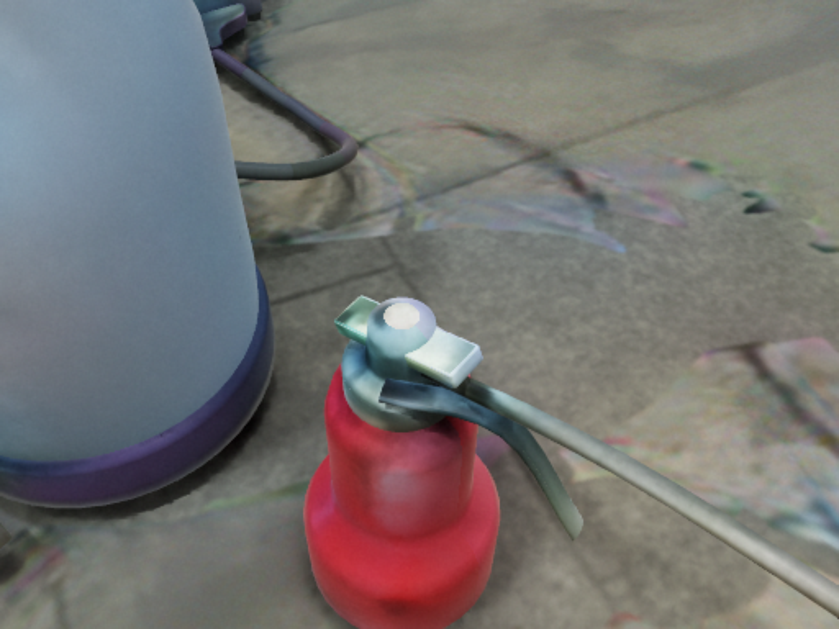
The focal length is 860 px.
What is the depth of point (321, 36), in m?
0.613
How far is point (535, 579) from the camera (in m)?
0.343
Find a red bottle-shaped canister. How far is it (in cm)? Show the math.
Location: (421, 547)
Edge pixels: (308, 487), (497, 526)
Size in the image = √((497 − 308)² + (526 − 487)²) = 193 px
Physical size ≈ 7.2 cm
Distance = focal length × physical size ÷ size in the image = 860 × 7.2 ÷ 193 = 32.1 cm
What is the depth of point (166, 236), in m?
0.281
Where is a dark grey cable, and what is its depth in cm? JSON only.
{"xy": [274, 169], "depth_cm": 42.2}
